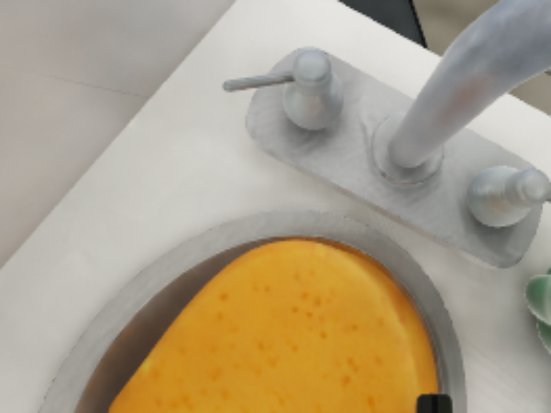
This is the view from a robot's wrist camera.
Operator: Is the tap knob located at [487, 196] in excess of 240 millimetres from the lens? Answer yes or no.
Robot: No
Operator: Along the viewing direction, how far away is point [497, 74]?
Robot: Depth: 74 millimetres.
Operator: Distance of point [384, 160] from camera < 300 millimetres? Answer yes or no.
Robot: Yes
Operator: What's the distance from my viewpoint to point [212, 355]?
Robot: About 199 millimetres.
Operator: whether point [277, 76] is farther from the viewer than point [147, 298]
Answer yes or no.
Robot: No
